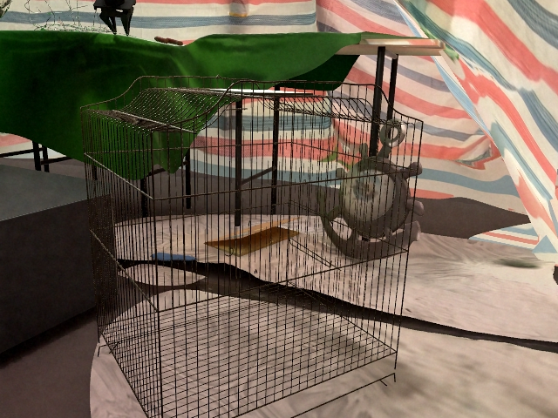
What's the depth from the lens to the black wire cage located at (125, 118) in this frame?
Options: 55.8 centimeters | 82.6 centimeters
55.8 centimeters
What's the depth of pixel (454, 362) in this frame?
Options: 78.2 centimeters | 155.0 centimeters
78.2 centimeters
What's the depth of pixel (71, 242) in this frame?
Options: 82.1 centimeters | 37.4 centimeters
82.1 centimeters
